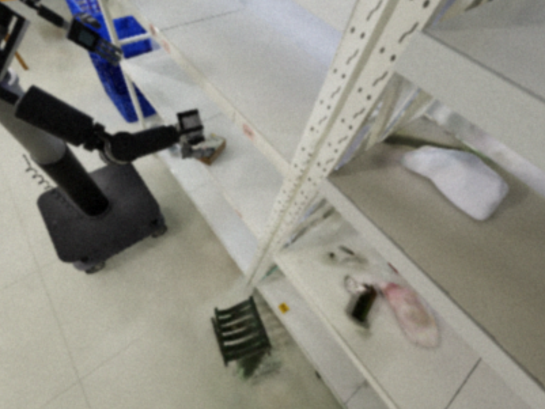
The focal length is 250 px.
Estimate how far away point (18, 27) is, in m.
0.473
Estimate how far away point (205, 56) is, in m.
0.837
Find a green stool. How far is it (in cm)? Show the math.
Pixel: (235, 311)
Edge pixels: (217, 338), (263, 325)
Apparent size = √((263 - 217)² + (338 - 325)²) = 48 px
Actual size ≈ 27.3 cm
Depth = focal length · actual size / apparent size = 250 · 27.3 / 48 = 142.2 cm
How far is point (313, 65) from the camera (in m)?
0.861
